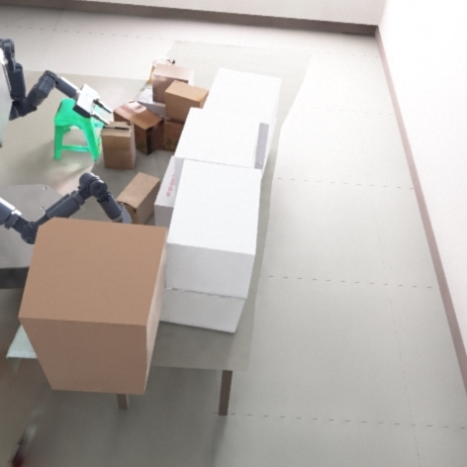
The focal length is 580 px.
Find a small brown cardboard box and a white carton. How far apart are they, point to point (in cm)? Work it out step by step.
Small brown cardboard box: pixel (125, 154), depth ≈ 281.1 cm
White carton: pixel (214, 216), depth ≈ 205.5 cm
Offset in the image plane ≈ 56.5 cm
Depth offset = 281.1 - 205.5 = 75.6 cm
Distance = sqrt(offset in the image plane^2 + depth offset^2) = sqrt(56.5^2 + 75.6^2) = 94.4 cm
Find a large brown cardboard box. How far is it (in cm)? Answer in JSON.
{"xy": [107, 319], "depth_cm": 167.3}
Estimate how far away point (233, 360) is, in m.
2.201
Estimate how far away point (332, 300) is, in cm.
306.6
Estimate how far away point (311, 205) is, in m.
3.545
